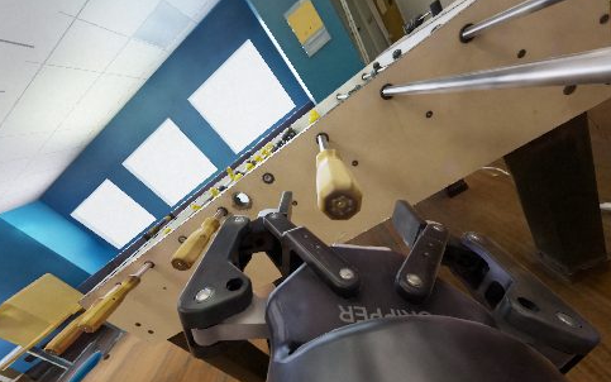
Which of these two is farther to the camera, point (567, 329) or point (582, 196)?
point (582, 196)

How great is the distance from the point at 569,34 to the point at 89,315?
104.5 centimetres

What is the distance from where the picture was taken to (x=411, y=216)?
0.133 metres

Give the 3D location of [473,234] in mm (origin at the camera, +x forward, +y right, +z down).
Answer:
(110, 96, 25)

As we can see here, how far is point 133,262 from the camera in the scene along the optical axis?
0.569 metres

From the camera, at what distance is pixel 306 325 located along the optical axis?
0.204 ft

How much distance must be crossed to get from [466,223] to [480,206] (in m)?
0.120

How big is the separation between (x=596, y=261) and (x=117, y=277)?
1408 millimetres

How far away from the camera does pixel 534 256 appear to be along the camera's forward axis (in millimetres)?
698

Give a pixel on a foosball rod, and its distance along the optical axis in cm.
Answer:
(521, 12), 23.6 cm

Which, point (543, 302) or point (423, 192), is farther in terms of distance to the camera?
point (423, 192)

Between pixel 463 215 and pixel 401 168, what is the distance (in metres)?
0.839

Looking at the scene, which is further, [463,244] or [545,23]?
[545,23]

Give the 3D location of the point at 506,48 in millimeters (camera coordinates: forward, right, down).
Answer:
(336, 351, -247)

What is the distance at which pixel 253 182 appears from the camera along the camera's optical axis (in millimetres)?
456

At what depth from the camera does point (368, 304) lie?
0.230ft

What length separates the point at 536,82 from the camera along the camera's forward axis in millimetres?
118

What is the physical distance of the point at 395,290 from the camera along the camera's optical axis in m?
0.076
